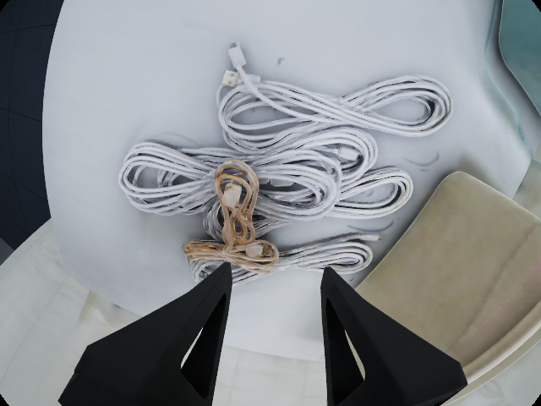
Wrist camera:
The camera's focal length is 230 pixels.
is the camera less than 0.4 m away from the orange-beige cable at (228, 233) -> Yes
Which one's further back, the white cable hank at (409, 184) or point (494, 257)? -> The white cable hank at (409, 184)
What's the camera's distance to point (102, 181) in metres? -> Approx. 0.196 m
